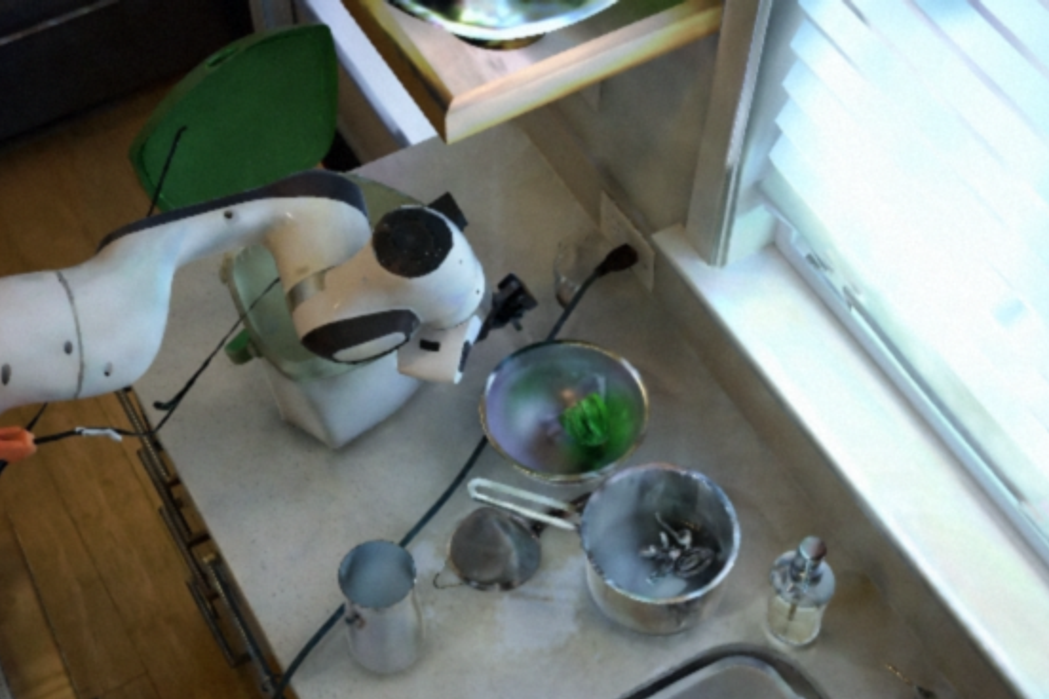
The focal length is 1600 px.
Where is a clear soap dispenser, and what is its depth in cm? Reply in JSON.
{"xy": [787, 625], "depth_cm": 174.3}
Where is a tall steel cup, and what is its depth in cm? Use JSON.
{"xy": [400, 641], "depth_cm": 170.1}
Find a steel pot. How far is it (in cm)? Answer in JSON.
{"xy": [669, 485], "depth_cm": 181.3}
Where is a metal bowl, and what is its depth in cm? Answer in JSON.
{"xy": [515, 418], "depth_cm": 192.8}
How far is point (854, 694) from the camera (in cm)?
175.4
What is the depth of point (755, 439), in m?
1.934
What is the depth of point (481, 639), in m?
1.785
